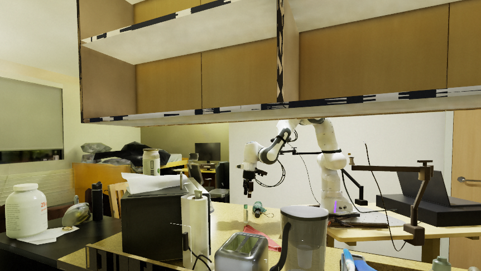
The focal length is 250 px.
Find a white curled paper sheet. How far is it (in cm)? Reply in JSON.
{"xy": [145, 180], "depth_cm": 111.9}
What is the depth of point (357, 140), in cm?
281.3
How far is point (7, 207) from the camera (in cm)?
139.8
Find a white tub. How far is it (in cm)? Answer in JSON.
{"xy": [27, 202], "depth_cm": 141.2}
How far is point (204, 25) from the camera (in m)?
0.829
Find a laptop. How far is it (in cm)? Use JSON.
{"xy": [432, 194], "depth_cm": 161.6}
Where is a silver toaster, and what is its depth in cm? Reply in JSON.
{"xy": [228, 255], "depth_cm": 77.1}
